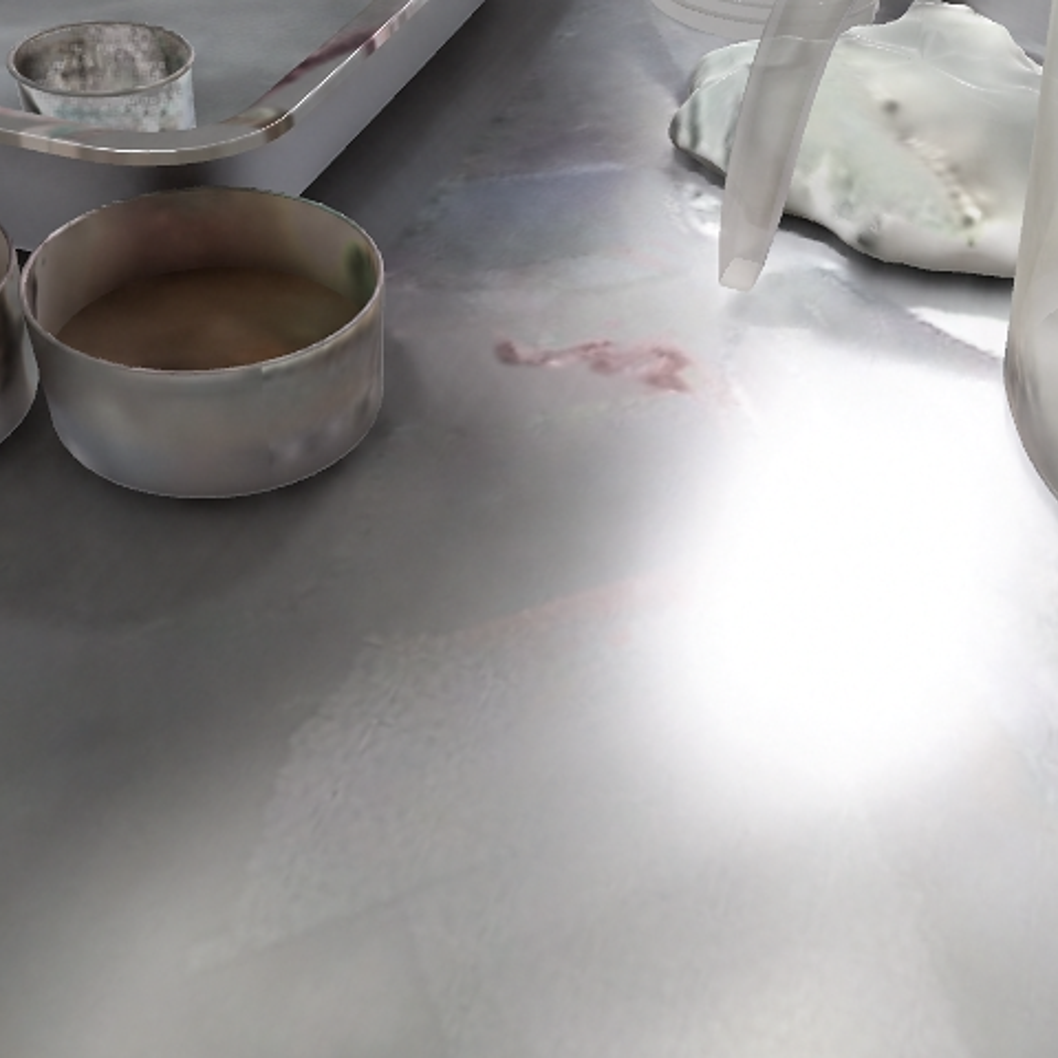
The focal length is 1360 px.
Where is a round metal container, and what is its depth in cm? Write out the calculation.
Position in the image: (170, 373)
Edge pixels: (30, 341), (382, 341)
Size in the image = 382 - 30 = 352 px
Physical size ≈ 6.1 cm
Distance = focal length · physical size / size in the image = 1360 · 6.1 / 352 = 23.6 cm
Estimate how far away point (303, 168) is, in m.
0.32
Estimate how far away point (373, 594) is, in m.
0.23
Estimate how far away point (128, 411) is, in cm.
23.5
